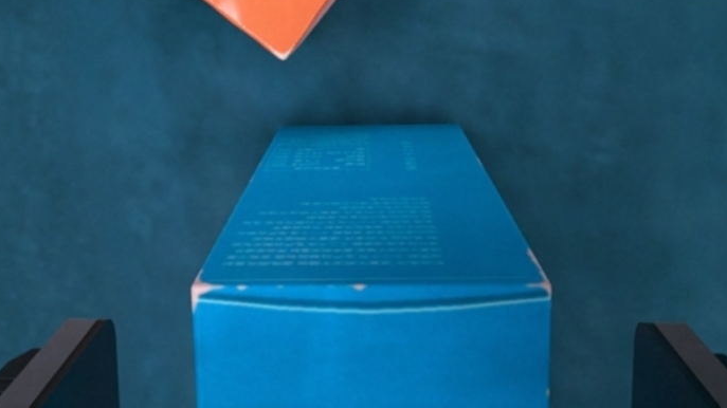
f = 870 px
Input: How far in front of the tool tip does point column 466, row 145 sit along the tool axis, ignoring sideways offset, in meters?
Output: 0.087 m.
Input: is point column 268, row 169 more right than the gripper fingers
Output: No.
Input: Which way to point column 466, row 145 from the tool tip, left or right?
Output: Right.
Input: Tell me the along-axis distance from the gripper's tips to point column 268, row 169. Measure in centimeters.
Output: 6.1 cm.
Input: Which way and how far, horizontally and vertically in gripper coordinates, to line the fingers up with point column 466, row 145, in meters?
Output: Right 0.025 m, up 0.020 m.
